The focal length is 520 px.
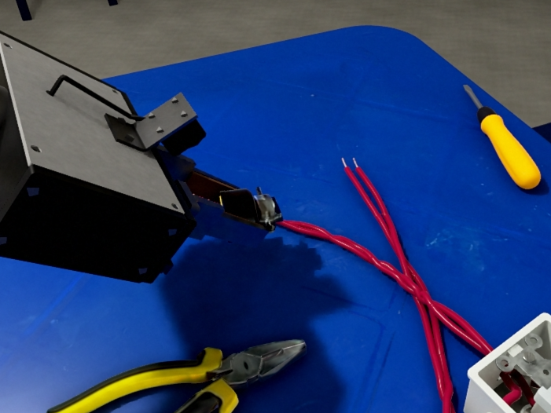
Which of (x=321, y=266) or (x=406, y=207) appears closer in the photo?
(x=321, y=266)

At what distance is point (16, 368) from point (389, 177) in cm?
32.5

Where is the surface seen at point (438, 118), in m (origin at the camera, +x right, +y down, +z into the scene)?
(0.168, -0.090, 0.529)

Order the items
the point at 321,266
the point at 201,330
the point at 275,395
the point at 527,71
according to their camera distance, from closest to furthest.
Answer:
the point at 275,395
the point at 201,330
the point at 321,266
the point at 527,71

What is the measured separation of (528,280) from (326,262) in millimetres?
150

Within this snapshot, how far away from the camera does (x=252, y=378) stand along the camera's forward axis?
1.073ft

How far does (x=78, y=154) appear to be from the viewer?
241mm

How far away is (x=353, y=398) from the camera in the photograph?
32.4 centimetres

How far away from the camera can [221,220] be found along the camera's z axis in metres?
0.331

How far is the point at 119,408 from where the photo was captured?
1.082 ft

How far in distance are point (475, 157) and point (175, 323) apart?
0.308m

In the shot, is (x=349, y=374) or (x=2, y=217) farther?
(x=349, y=374)

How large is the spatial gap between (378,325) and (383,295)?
26mm

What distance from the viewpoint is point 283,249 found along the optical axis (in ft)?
1.361

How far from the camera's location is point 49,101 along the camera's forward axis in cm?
26.7

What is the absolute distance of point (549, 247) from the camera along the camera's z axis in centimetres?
40.0

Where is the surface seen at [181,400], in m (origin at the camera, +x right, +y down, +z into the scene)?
(-0.059, 0.121, 0.331)
